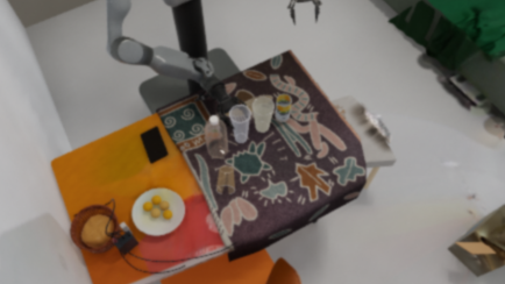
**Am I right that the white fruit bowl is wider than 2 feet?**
nope

